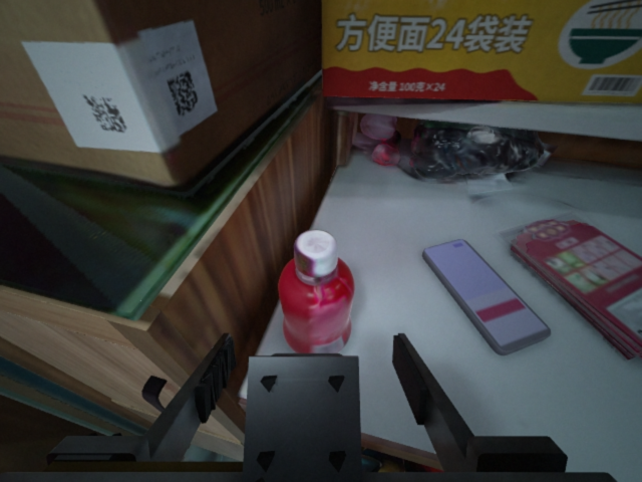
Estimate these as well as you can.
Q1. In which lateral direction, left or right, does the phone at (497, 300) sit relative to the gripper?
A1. Right.

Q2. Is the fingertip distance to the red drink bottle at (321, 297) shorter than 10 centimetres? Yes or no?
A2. Yes.

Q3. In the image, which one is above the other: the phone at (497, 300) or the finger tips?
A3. In the image, the phone at (497, 300) is above the finger tips.

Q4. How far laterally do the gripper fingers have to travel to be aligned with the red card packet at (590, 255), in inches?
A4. Approximately 14.3 inches to the right.

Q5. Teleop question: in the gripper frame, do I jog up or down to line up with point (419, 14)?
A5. To aim directly at point (419, 14), the end effector must shift, in its own frame, up.

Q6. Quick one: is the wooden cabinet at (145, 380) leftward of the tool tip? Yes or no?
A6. Yes.

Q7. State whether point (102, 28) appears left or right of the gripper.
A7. Point (102, 28)? left.

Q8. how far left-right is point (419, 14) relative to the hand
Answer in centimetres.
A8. 12.5 centimetres to the right, more or less.

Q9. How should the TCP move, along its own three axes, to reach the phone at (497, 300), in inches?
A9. Go 8.5 inches to the right, 1.4 inches down and 6.4 inches forward.

